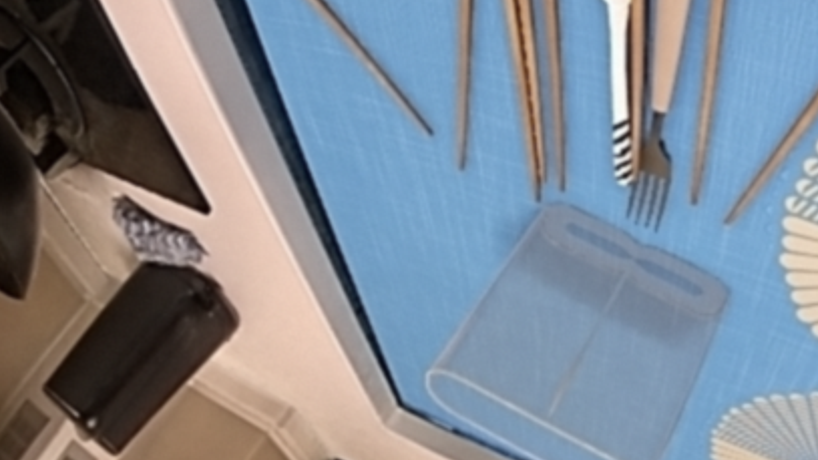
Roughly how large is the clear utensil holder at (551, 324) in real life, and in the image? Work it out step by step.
True span ≈ 15.3 cm
Opposite edges: (526, 454), (634, 239)
Span in the image = √((634 - 526)² + (454 - 239)²) = 241 px
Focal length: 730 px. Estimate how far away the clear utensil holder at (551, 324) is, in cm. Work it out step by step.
Distance = focal length × true span / span in the image = 730 × 15.3 / 241 = 46.3 cm
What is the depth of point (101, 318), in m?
0.799
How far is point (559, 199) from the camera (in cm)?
47.4
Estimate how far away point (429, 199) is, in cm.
55.5
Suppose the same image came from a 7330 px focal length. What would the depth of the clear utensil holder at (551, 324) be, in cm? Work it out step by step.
Distance = focal length × true span / span in the image = 7330 × 15.3 / 241 = 465.3 cm
